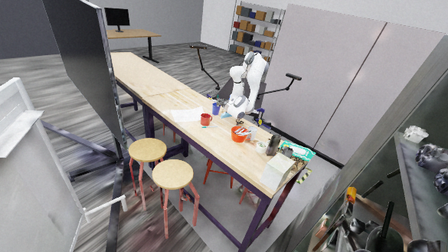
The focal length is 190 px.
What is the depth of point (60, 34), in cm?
182.7
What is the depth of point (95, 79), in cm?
144.3
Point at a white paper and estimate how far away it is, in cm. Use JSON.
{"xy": [183, 112], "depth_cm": 173.6}
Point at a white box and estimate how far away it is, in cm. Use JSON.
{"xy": [281, 168], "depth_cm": 109.0}
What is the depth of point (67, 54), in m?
1.88
